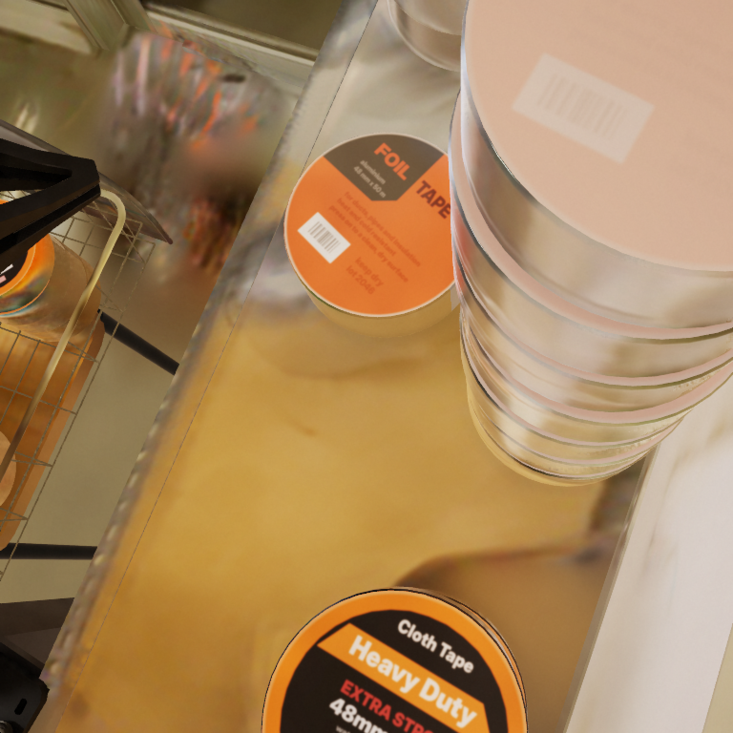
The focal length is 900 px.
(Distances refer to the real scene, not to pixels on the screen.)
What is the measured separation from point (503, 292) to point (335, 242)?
29.6cm

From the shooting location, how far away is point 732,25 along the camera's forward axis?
0.769ft

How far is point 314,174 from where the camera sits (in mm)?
592

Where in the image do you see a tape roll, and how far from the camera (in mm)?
(60, 277), 1044 mm

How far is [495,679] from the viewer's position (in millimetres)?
435

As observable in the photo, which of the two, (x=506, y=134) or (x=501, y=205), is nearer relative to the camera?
(x=506, y=134)

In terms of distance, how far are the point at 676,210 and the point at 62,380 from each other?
103.3 cm

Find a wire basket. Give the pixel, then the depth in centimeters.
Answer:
[36, 399], 100.2 centimeters

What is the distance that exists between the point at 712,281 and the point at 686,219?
1.7 cm

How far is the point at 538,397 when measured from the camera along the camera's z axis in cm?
38.1

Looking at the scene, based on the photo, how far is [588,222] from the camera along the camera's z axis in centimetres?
22.7

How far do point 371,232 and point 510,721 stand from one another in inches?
11.93

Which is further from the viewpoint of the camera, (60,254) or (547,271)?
(60,254)

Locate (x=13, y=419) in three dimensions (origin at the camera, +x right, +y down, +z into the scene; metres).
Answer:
(-0.448, 0.067, 1.142)

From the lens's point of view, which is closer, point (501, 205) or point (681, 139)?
point (681, 139)

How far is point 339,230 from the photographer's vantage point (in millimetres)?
582

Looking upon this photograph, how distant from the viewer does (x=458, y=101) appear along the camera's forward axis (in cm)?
29.7

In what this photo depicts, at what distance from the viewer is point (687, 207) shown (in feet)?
0.740

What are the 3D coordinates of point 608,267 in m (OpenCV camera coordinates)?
(0.063, -0.026, 0.235)
